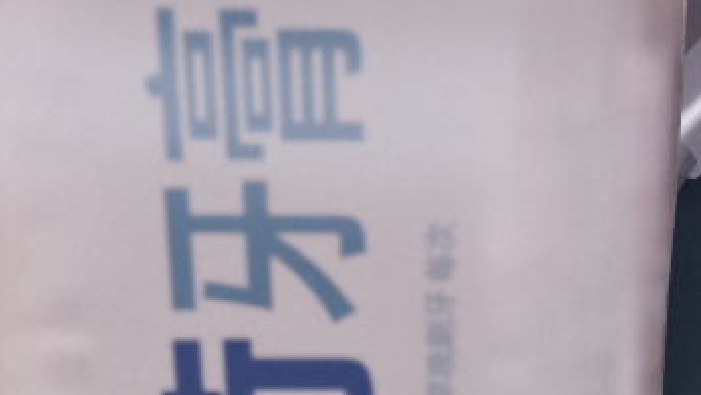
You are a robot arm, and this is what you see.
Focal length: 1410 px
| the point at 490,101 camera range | 10.9 cm. |
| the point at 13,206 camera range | 11.4 cm. |
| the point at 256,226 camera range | 11.3 cm. |
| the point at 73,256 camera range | 11.5 cm. |
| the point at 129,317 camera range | 11.6 cm. |
